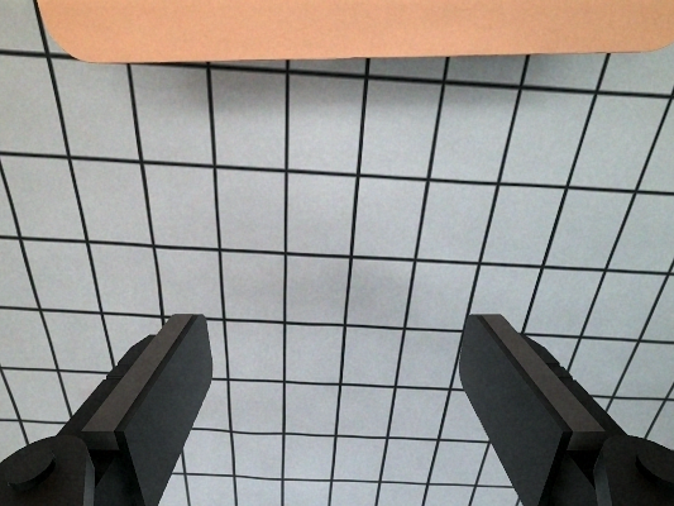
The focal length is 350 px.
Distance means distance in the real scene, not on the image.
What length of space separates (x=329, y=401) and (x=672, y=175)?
0.794ft

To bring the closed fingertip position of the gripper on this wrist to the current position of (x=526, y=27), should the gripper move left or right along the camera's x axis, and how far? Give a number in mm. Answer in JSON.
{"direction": "right", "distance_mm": 60}

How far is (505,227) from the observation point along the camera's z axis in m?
0.202

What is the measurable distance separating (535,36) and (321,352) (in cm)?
19.3

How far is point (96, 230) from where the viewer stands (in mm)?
196

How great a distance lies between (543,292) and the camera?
0.219 metres

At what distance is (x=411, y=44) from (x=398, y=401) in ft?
0.717

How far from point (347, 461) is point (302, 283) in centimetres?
15.3

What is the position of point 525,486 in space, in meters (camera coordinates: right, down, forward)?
(0.034, 0.043, 0.065)

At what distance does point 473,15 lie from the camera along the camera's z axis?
0.110 m

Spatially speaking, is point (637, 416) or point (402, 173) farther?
point (637, 416)

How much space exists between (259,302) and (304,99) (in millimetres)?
120

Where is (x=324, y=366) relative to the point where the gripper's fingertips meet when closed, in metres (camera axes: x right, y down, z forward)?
(-0.008, 0.052, 0.142)

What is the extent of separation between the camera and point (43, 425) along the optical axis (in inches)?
9.74

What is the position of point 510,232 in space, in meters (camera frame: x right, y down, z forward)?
(0.099, -0.012, 0.203)

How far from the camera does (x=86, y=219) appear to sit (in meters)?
0.193

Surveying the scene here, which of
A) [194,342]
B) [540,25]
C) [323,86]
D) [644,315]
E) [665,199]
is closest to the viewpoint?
[194,342]

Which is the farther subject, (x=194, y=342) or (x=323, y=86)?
(x=323, y=86)

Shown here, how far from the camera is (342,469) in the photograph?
0.270m

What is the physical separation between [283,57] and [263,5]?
15mm

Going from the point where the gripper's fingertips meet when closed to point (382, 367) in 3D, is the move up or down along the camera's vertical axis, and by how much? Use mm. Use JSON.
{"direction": "down", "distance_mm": 53}

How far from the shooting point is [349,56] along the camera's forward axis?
0.371 feet

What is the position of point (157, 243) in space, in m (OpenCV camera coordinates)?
(-0.104, -0.005, 0.199)

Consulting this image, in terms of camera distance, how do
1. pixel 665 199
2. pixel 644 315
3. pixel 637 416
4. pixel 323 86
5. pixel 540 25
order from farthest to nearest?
pixel 637 416 > pixel 644 315 > pixel 665 199 > pixel 323 86 > pixel 540 25

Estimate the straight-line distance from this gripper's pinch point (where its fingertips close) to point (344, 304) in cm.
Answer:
12.6

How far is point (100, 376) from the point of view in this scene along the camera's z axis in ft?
0.764

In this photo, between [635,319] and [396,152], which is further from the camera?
[635,319]
